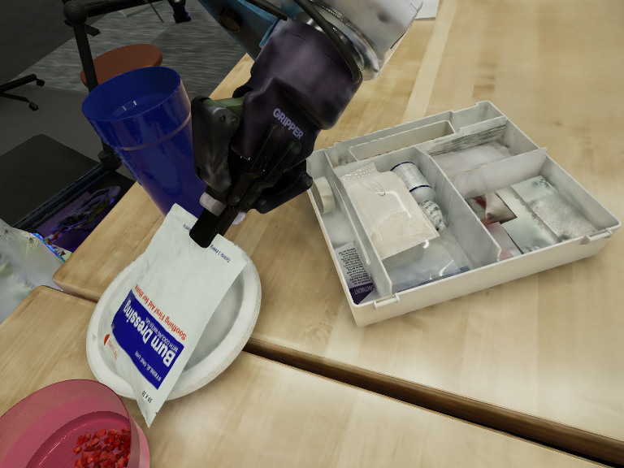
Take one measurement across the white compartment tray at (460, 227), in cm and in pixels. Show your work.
True span ≈ 23.2 cm
Opposite edges: (325, 241), (562, 168)
Apparent span = √((562 - 325)² + (241 - 168)²) = 248 px
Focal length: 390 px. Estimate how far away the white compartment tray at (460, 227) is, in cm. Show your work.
Distance = focal length · true span / apparent span = 390 · 23.2 / 248 = 36.5 cm
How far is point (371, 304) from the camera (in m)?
0.30
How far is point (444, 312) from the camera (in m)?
0.33
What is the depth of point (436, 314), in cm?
33.2
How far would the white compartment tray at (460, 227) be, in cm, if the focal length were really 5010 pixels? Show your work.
Distance = focal length · true span / apparent span = 5010 · 23.2 / 248 = 468.7 cm
